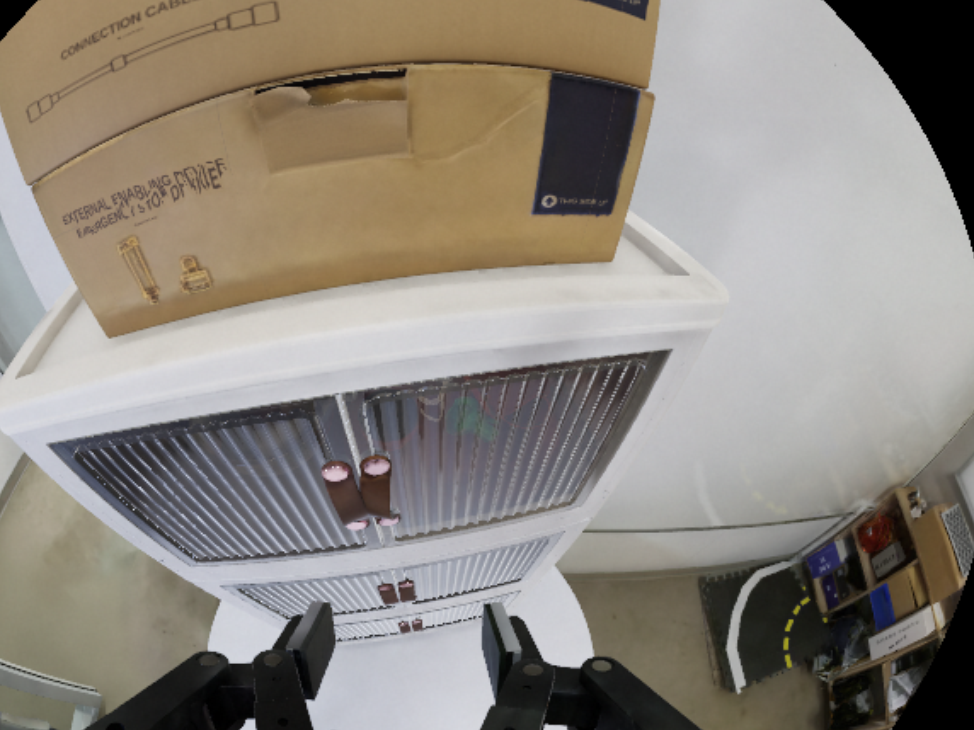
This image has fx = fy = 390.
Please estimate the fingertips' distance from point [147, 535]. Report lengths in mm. 256 mm
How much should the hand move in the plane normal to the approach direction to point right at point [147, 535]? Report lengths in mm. 227 mm left, 26 mm down
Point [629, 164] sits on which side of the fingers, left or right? right
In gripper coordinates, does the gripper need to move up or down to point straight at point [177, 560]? down
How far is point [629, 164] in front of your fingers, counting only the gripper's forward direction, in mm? 24 mm
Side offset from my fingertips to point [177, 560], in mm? 231 mm left
